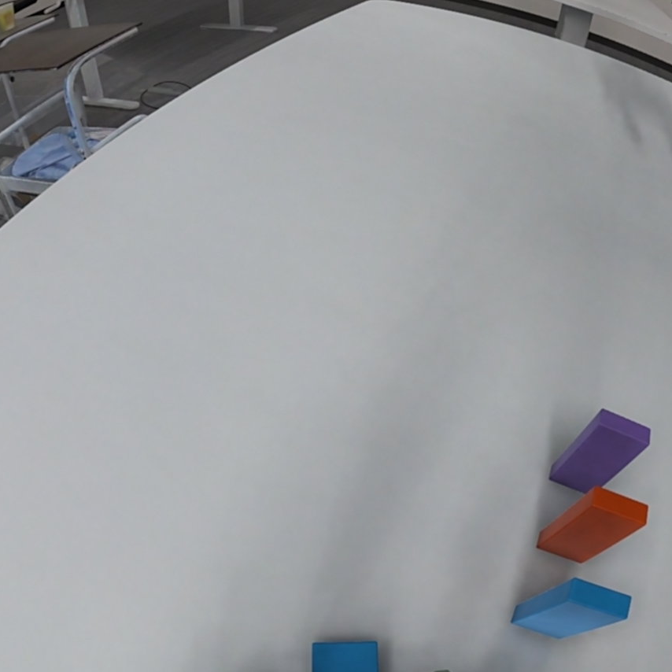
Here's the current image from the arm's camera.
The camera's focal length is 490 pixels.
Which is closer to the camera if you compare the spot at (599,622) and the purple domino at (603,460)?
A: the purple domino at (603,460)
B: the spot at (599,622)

B

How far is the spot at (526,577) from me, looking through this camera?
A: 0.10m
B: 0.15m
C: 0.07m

B

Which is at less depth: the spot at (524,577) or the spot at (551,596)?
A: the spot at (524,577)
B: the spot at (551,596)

B

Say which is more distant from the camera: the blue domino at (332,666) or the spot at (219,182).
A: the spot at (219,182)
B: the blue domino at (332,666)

A

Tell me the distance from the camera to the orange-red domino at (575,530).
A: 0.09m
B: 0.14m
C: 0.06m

B

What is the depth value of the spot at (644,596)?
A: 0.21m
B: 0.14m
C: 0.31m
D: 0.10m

B

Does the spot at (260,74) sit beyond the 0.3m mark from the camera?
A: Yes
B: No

A

